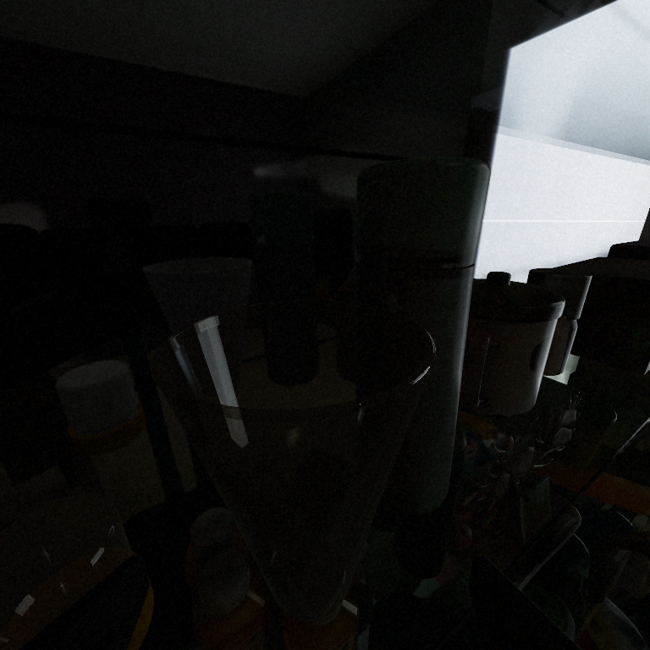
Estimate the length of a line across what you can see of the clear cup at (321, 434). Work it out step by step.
Actual size ≈ 7.4 cm
Edge pixels: (218, 491), (428, 377)
Size in the image = √((428 - 218)² + (491 - 377)²) = 239 px
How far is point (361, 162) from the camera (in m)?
0.228
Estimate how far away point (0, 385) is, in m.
0.156
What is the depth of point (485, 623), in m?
0.081
